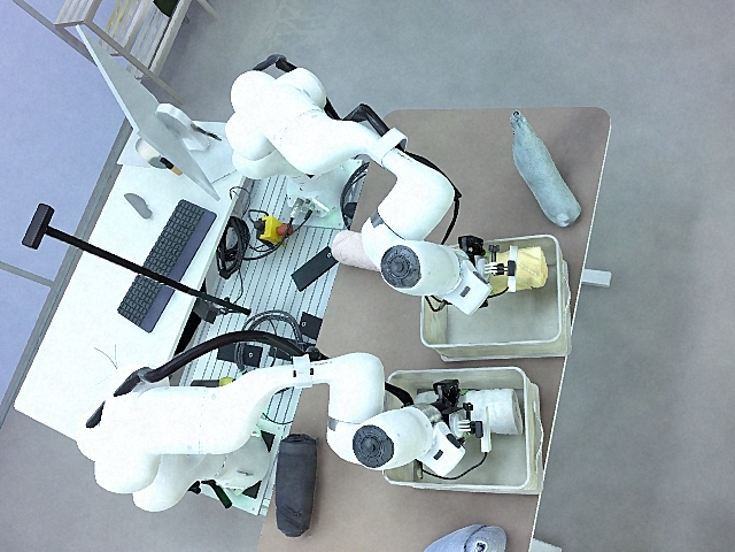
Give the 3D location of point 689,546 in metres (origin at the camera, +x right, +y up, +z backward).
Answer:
(0.952, -0.799, -1.749)

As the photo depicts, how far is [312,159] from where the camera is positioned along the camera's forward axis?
3.436ft

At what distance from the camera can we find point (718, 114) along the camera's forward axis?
2145 millimetres

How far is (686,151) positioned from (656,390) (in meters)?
0.882

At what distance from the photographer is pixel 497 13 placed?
2.752 metres

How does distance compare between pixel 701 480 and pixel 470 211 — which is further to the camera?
pixel 701 480

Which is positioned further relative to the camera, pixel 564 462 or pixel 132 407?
pixel 564 462

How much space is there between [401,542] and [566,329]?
56.4 centimetres

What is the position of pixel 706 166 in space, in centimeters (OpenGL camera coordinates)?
(120.4, 38.9, -210.0)

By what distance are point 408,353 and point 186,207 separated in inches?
38.69

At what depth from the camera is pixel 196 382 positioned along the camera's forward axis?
1759 mm

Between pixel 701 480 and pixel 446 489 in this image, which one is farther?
pixel 701 480

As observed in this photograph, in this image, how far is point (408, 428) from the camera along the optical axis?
37.83 inches

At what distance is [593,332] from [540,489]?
105.2cm

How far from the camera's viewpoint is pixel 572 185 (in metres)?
1.344

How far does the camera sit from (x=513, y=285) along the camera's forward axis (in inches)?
40.76

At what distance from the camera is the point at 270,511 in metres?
1.399

